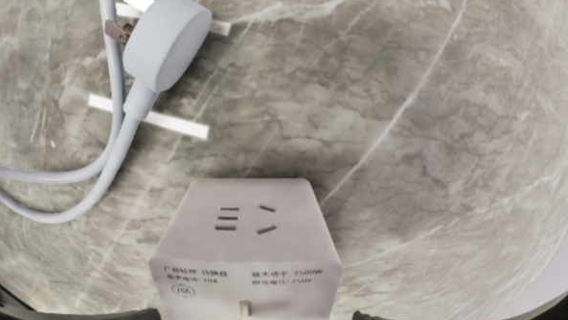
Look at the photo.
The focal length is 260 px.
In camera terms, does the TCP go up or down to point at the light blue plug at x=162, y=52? up
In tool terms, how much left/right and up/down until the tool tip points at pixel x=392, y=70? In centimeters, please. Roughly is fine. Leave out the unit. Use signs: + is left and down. [-6, -9]
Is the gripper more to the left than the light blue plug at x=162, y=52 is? No
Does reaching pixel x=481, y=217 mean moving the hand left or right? right
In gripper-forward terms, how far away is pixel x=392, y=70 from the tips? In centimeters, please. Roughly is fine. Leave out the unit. 4
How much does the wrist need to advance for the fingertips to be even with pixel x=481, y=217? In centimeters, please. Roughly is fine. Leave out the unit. 5
